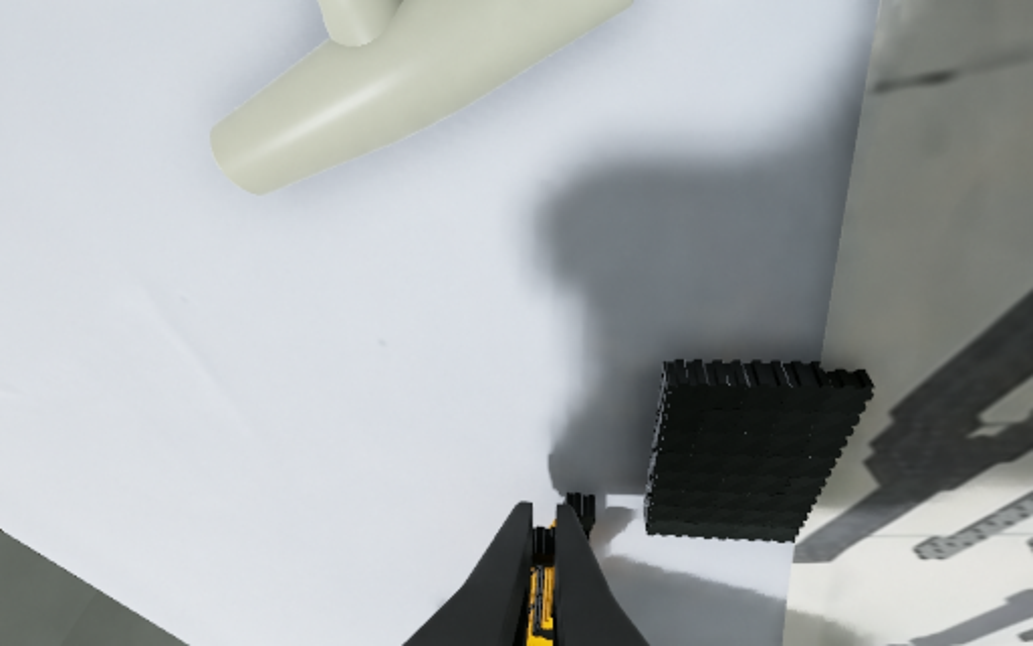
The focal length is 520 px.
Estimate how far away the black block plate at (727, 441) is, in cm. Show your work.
Physical size: about 3.3 cm
Opposite edges: (652, 444), (840, 455)
Size in pixels = sqrt((840 - 652)^2 + (455 - 444)^2) = 188 px
Distance from the camera = focal length * physical size / size in pixels = 520 * 3.3 / 188 = 9.1 cm
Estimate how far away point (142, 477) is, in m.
0.14
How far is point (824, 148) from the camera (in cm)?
6.5
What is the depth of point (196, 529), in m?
0.16
